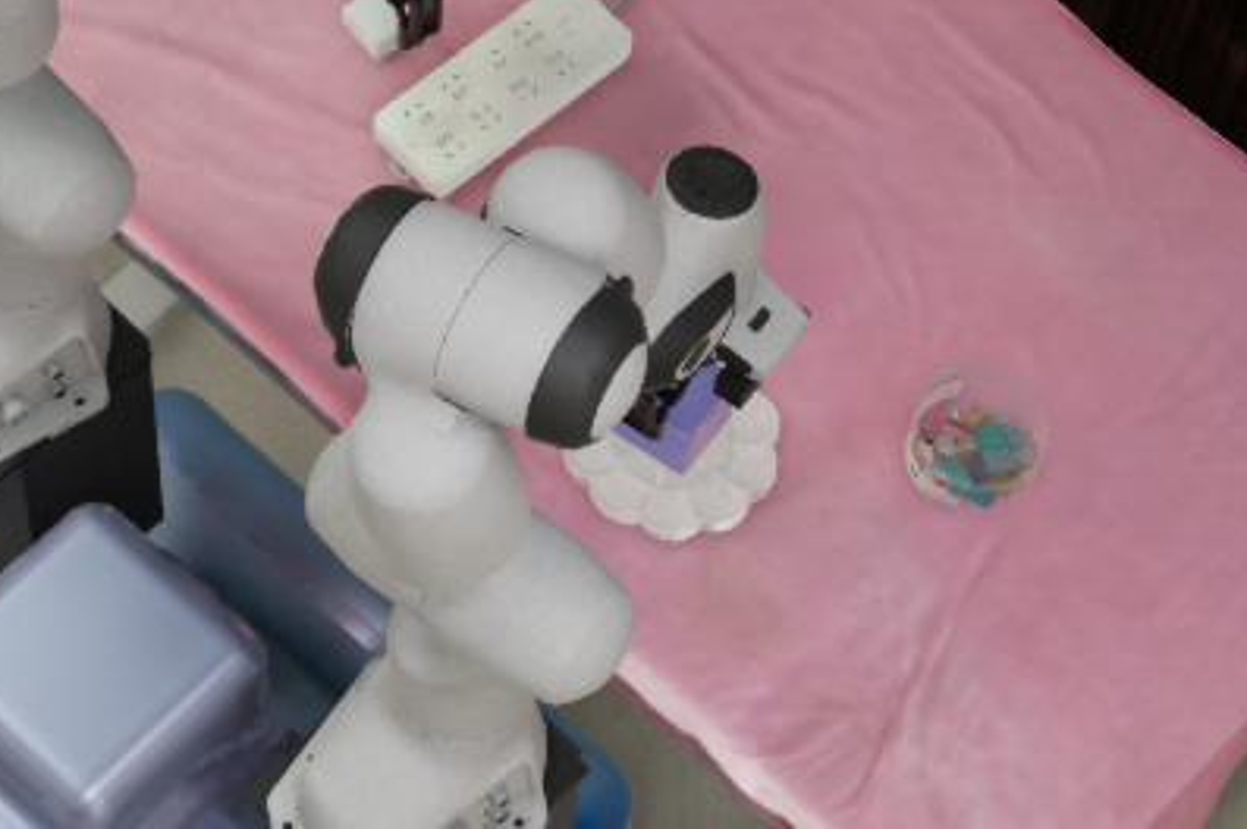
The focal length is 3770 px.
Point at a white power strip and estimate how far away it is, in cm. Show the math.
Location: (428, 127)
Opposite edges: (468, 44), (533, 131)
Apparent size = sqrt((533 - 468)**2 + (131 - 44)**2) = 109 px
Real size ~ 9.6 cm
Distance from the camera = focal length * real size / apparent size = 3770 * 9.6 / 109 = 332.0 cm
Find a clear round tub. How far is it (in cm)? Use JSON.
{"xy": [937, 485], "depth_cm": 302.7}
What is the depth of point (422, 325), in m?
2.31
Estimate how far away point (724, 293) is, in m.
2.72
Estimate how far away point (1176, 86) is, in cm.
391.9
